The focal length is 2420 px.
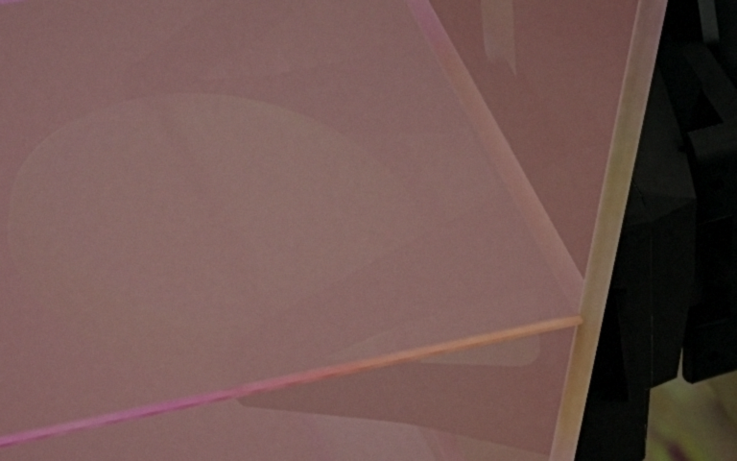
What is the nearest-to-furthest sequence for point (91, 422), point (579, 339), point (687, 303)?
point (91, 422), point (579, 339), point (687, 303)

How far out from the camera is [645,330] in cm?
44.0

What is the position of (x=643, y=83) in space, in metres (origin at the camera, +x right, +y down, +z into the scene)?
(0.041, -0.022, 0.359)

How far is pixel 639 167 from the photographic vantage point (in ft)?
1.411

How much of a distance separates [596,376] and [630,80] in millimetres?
107

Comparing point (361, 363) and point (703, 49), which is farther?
point (703, 49)

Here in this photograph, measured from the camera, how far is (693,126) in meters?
0.456

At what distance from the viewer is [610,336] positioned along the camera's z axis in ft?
1.474

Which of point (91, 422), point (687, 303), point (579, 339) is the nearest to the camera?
point (91, 422)

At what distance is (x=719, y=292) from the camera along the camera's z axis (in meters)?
0.468

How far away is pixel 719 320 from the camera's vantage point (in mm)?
465

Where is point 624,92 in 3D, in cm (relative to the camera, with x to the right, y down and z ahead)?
(3.8, -2.1, 36.1)

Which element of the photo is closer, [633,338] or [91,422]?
[91,422]

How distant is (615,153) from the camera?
0.369m

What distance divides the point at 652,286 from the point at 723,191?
0.078 ft

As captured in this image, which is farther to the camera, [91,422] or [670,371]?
[670,371]

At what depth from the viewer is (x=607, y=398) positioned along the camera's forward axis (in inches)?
17.79

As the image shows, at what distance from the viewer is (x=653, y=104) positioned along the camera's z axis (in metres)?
0.447

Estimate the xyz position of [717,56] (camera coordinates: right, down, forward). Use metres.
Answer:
(0.066, -0.033, 0.458)

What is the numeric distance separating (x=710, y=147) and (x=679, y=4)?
0.039 meters

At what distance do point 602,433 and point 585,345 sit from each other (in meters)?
0.066

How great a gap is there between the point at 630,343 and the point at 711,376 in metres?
0.041

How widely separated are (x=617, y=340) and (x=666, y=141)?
0.127 ft
